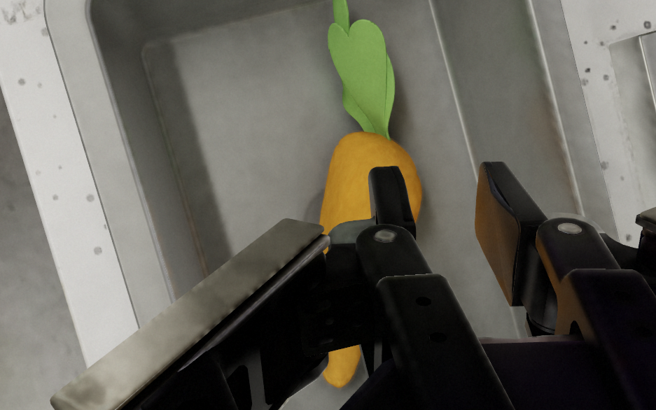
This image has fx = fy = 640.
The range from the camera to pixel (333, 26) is 26.8 cm.
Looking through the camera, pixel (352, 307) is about 12.6 cm away.
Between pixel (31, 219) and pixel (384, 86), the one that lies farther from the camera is pixel (31, 219).
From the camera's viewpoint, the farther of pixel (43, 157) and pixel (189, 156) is pixel (189, 156).
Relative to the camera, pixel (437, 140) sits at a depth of 31.4 cm.
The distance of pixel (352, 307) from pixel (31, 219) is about 72.3 cm.
